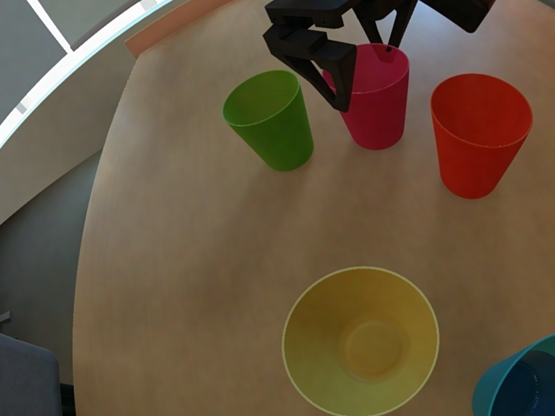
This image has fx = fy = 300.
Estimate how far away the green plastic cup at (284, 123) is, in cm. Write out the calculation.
Actual size ≈ 10.2 cm
Endpoints: (244, 81), (312, 152)
Size in the image = √((312 − 244)² + (152 − 81)²) = 98 px
Depth = focal length × actual size / size in the image = 300 × 10.2 / 98 = 31.2 cm
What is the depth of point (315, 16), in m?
0.157
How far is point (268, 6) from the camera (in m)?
0.178
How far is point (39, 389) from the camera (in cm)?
20.7
